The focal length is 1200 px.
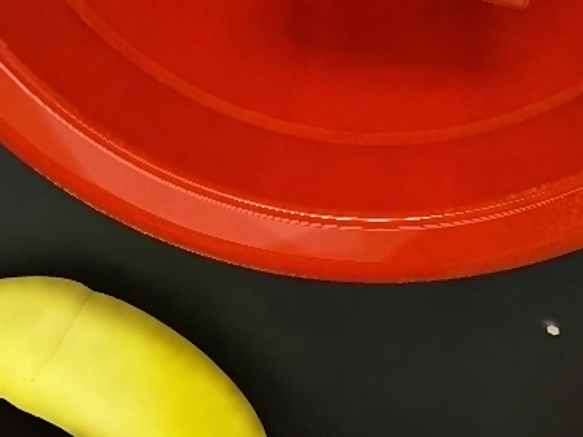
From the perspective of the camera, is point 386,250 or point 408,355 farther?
point 408,355

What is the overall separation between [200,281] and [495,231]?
0.087 m

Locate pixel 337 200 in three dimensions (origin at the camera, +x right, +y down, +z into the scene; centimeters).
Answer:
(0.8, -0.3, 19.9)

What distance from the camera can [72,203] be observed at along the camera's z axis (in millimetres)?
259

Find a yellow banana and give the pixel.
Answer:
[144, 399]

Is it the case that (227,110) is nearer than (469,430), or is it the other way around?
(227,110)

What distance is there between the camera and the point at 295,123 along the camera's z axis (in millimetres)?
210

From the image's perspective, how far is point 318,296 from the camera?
0.859ft

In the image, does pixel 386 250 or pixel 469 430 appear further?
pixel 469 430

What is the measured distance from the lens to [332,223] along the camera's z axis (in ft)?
0.647

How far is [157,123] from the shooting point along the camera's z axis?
202mm

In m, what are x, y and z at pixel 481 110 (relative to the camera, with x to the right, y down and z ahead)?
(0.033, -0.019, 0.208)

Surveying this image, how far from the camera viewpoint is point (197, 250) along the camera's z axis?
0.667ft

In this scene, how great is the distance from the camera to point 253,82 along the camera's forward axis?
0.214 metres

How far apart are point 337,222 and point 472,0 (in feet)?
0.187

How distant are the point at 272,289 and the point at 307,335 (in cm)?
1.4

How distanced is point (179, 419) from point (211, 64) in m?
0.076

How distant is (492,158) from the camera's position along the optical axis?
20.1cm
